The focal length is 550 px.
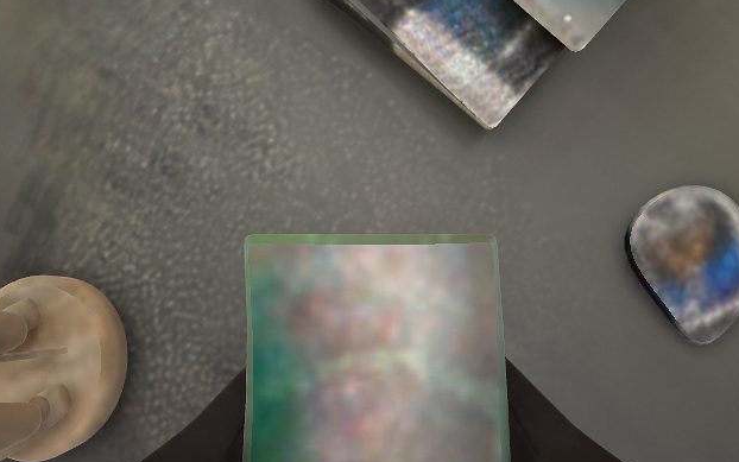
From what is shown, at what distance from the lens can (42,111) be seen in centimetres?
25.3

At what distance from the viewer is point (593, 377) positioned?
0.238 metres

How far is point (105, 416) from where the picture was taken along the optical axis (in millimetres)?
229

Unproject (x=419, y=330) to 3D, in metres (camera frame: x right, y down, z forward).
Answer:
(0.006, 0.013, 0.070)

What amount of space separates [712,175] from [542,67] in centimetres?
9.6

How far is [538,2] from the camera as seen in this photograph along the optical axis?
21.1cm

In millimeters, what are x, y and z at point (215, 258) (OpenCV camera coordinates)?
(-68, 12, 245)

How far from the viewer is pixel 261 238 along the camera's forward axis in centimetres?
7.1

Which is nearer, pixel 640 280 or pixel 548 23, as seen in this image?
pixel 548 23

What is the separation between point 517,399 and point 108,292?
0.212 metres

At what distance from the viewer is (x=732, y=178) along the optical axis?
24.9cm

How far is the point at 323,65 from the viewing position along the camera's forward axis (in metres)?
0.255

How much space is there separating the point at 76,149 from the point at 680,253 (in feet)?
0.896

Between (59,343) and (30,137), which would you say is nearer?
(59,343)

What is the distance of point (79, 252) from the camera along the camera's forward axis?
0.804 ft

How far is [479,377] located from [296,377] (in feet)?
0.075

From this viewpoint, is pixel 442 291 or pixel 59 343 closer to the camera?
pixel 442 291

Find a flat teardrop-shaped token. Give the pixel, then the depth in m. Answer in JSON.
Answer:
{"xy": [682, 227], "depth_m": 0.244}
